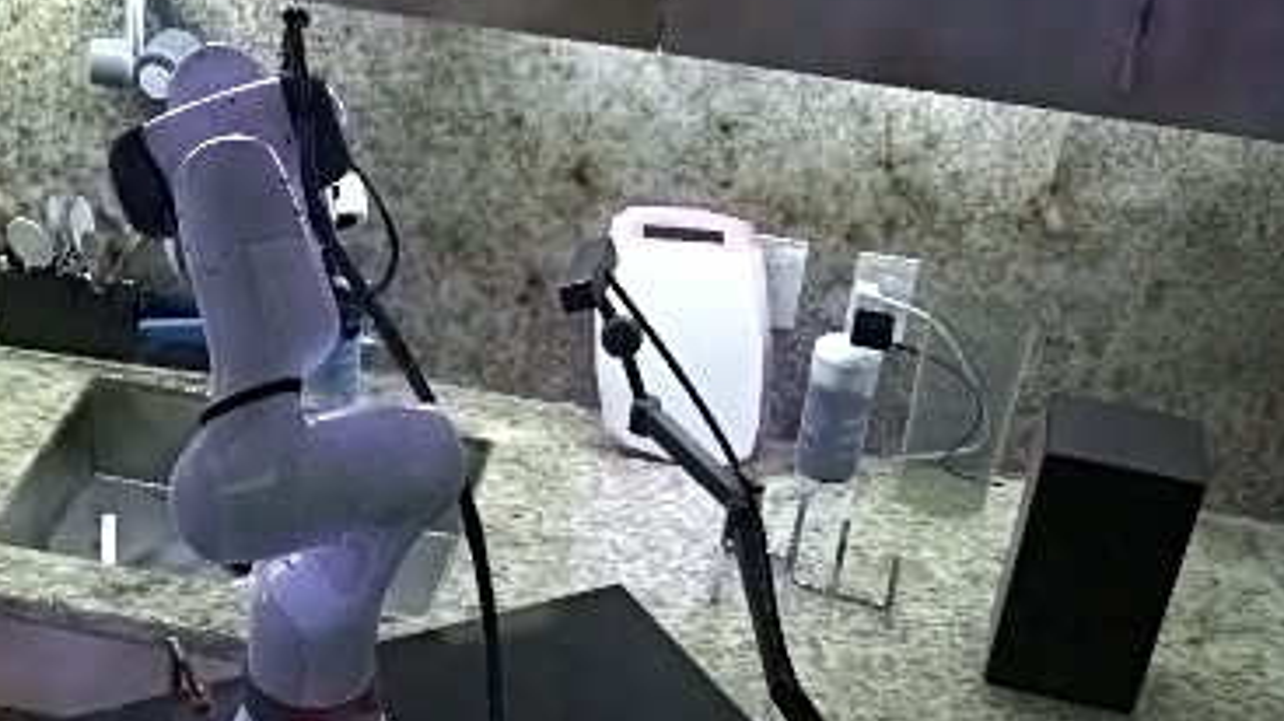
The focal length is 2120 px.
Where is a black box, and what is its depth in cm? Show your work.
Location: (1082, 593)
Edges: (1058, 699), (1137, 406)
Span in pixels = √((1137 − 1058)² + (699 − 406)²) = 303 px
True span ≈ 32.2 cm
Depth = focal length × true span ÷ span in pixels = 2120 × 32.2 ÷ 303 = 225.3 cm
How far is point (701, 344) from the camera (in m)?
2.57
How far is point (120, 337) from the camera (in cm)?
269.0
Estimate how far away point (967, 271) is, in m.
2.52
